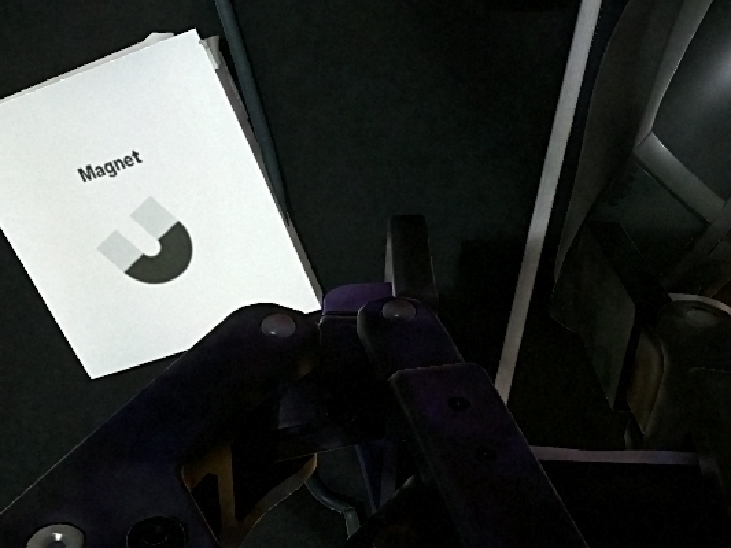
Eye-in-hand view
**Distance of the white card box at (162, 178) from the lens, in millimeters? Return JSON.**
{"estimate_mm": 238}

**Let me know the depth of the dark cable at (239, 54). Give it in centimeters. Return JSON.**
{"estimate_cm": 22.9}

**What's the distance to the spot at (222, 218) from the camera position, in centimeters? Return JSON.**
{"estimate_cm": 24.4}

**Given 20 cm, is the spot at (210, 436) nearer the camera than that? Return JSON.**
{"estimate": true}

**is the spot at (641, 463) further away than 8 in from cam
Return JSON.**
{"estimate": false}

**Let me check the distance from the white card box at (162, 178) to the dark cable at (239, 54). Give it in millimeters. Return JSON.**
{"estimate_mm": 43}

